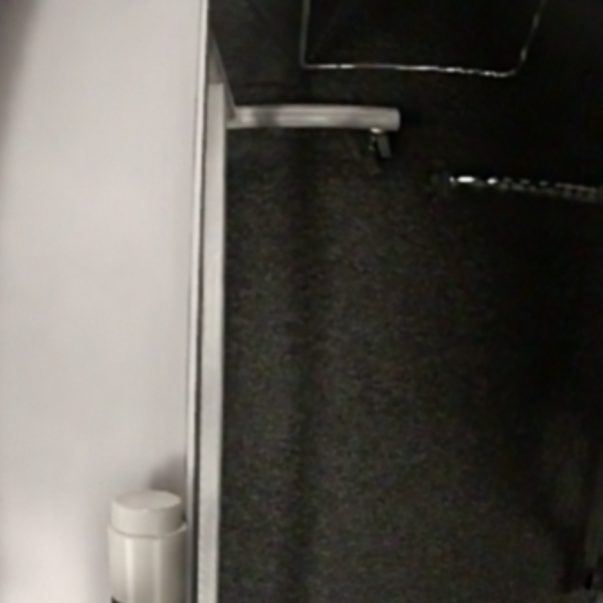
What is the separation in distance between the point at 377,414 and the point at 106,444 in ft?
2.247

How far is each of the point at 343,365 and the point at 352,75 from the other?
21.73 inches

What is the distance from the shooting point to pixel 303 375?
2.420ft

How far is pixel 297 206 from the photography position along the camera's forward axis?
77.9 cm

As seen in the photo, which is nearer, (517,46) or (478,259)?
(478,259)

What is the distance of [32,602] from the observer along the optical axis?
76 mm

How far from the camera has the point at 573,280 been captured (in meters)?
0.762

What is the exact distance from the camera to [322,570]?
68.9cm

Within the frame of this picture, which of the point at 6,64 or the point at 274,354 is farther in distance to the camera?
the point at 274,354

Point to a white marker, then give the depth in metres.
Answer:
(140, 527), 0.067 metres

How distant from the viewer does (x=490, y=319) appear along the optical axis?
2.465 ft

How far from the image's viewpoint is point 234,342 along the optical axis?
74.6 centimetres

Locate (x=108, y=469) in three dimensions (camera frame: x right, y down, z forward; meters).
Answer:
(-0.039, 0.034, 0.082)

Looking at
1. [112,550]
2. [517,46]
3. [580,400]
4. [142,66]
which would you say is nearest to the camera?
[112,550]

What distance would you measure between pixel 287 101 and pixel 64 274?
0.813 meters

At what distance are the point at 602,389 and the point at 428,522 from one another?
0.420 m

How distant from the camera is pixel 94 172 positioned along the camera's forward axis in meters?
0.091

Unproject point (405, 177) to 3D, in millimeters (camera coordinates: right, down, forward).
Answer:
(190, -223, 787)
